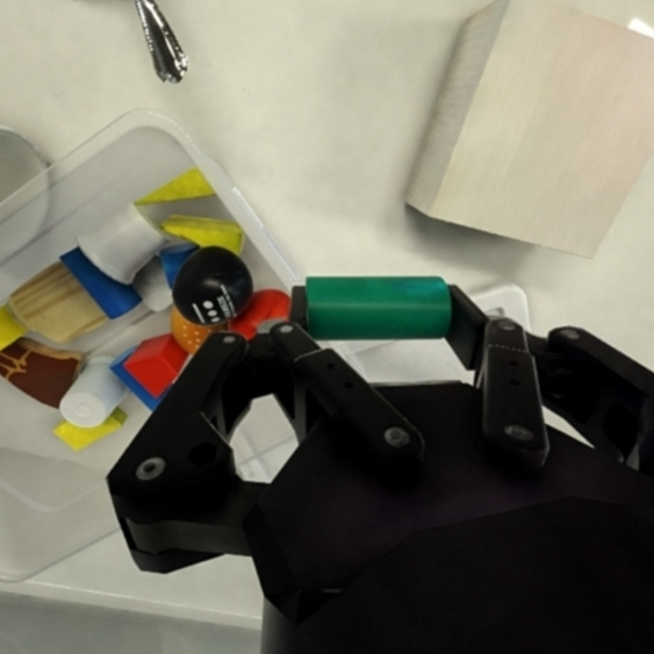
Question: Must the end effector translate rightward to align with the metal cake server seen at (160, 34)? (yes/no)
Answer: no

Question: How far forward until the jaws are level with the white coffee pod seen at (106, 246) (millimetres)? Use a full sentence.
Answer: Moving straight along its axis, the tool tip reaches the level of the white coffee pod seen at (106, 246) after 95 mm.

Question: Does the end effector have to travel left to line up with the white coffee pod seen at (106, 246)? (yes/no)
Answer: yes

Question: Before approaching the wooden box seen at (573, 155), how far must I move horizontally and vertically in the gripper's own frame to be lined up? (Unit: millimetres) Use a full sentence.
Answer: The gripper should go 145 mm to the right and 58 mm up.

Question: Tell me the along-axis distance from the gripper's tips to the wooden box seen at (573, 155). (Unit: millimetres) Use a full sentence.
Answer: The approach depth from the fingertips to the wooden box seen at (573, 155) is about 86 mm.

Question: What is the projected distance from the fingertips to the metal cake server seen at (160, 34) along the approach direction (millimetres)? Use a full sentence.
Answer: Looking down the gripper's axis, the fingertips are behind the metal cake server seen at (160, 34) by 83 mm.

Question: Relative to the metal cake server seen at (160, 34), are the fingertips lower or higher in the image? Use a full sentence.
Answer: In the image, the fingertips appear lower than the metal cake server seen at (160, 34).

